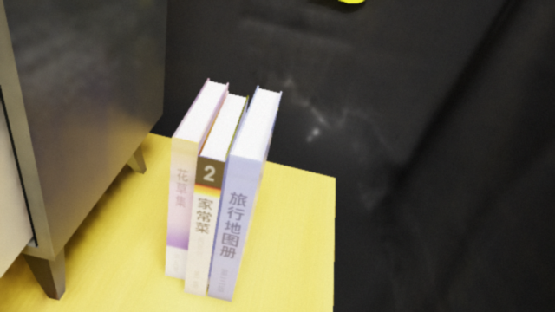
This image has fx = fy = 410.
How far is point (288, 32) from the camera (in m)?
0.802
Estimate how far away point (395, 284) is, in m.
1.169
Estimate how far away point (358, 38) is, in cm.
79.3
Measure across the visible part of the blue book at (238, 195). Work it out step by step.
Real span ≈ 27.4 cm
Edges: (215, 298), (263, 89)
Span in pixels = √((263 − 215)² + (298 − 89)²) = 214 px
